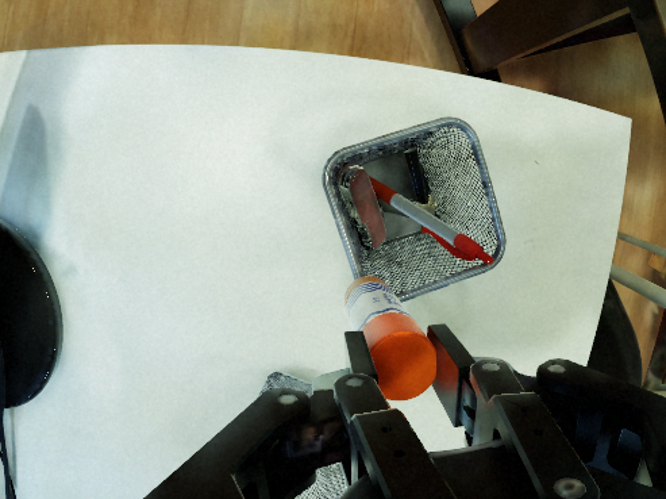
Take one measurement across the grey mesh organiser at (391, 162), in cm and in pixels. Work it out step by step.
Actual size ≈ 9.9 cm
Edge pixels: (390, 132), (442, 287)
Size in the image = sqrt((442 - 390)^2 + (287 - 132)^2) = 163 px
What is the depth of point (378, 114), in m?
0.362
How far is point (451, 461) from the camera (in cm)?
9.1
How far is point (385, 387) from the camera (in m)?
0.157
